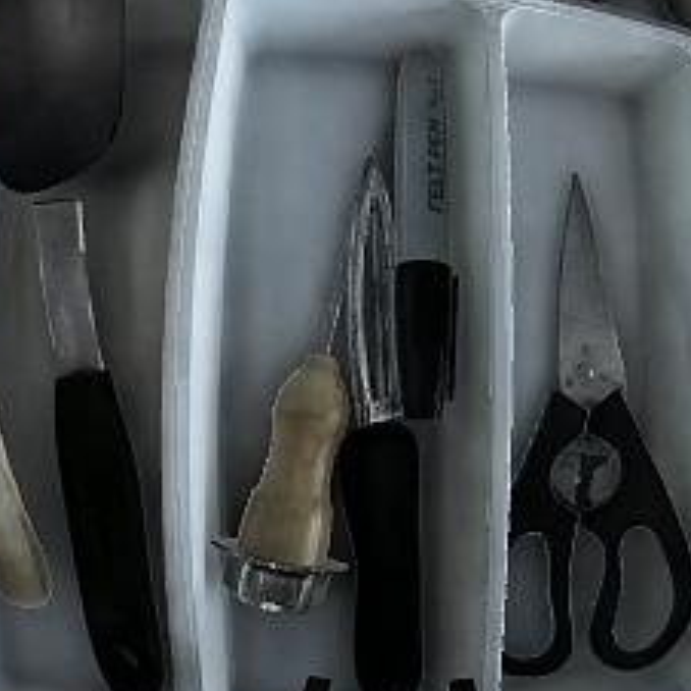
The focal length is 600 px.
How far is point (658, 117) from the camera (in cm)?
23.6
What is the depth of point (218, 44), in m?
0.17
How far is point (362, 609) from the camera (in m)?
0.18
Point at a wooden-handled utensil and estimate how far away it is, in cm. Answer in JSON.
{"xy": [279, 576], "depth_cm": 16.4}
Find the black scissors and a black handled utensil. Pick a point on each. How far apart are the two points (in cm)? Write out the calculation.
Black scissors: pixel (606, 515), depth ≈ 20.2 cm
Black handled utensil: pixel (395, 625), depth ≈ 18.3 cm
Difference across the image ≈ 8.4 cm
Depth difference = 20.2 − 18.3 = 1.9 cm
Straight-line distance = √(difference across the image² + depth difference²) = √(8.4² + 1.9²) = 8.6 cm
